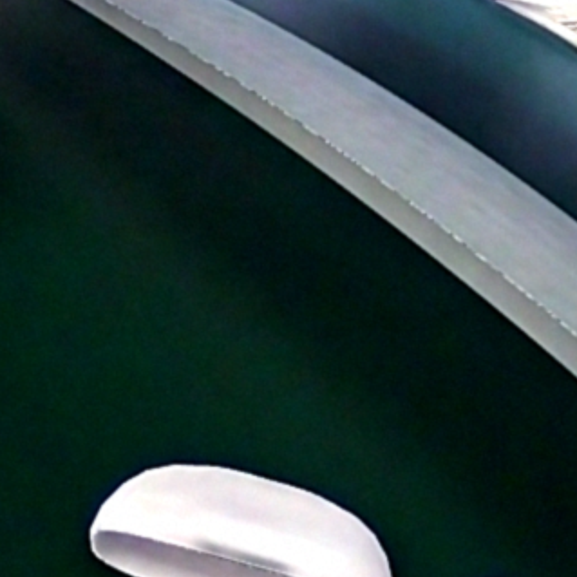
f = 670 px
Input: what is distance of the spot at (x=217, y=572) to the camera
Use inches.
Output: 7.9 inches or so.
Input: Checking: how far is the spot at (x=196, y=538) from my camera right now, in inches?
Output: The camera is 7.0 inches from the spot at (x=196, y=538).
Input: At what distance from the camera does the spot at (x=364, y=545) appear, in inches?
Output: 7.5 inches, roughly.
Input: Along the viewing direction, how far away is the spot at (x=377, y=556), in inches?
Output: The camera is 7.4 inches from the spot at (x=377, y=556).
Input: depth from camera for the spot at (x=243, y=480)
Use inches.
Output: Approximately 8.0 inches.
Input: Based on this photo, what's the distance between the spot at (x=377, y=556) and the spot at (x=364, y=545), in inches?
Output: Somewhere around 0.2 inches.
